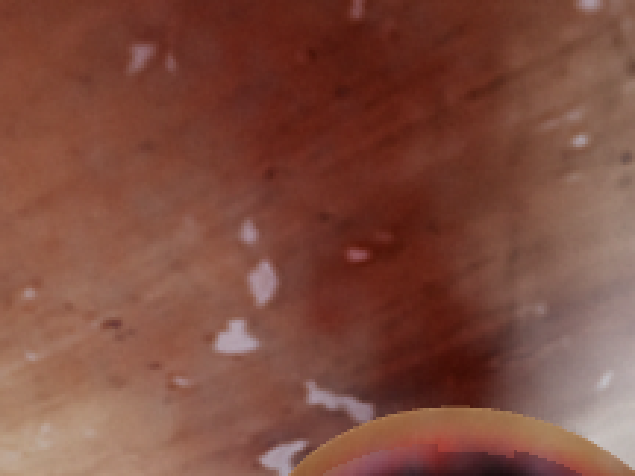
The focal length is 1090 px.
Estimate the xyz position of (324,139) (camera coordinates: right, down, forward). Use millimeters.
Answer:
(1, -10, 109)

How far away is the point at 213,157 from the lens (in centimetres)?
11.3

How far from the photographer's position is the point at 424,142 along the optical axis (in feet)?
0.353

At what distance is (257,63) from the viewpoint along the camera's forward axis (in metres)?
0.107

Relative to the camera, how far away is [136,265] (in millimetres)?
120

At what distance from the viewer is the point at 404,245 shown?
11.3 cm

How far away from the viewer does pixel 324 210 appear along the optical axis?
113 mm

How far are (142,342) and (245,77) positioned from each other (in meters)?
0.034

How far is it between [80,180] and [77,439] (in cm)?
3.4

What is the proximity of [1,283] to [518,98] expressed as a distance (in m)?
0.060

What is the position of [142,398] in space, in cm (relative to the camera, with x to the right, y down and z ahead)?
(-2.0, 1.8, 12.8)

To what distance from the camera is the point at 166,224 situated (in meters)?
0.117

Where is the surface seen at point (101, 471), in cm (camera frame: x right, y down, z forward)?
(-2.6, 2.8, 13.4)

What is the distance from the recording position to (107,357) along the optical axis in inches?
4.96

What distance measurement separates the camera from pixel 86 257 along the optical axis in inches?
4.74

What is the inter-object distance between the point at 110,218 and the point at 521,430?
0.063 meters

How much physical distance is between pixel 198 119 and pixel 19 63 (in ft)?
0.058
